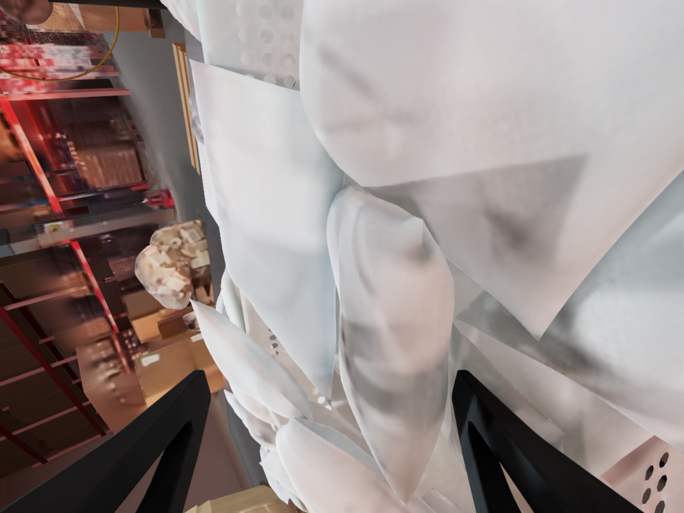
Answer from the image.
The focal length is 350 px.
In this image, the depth of point 274,28 is roughly 20cm.
Of the pair point 418,177 and point 541,133, the one farther out is point 418,177.
Along the camera's viewing axis, point 475,375 is 11cm out.
Comparing point 424,385 with point 576,258, the object at greater depth is point 424,385.
Judging by eye, the white pouch at 385,305 is 8cm from the camera.
In this image, the depth of point 426,109 is roughly 8cm.
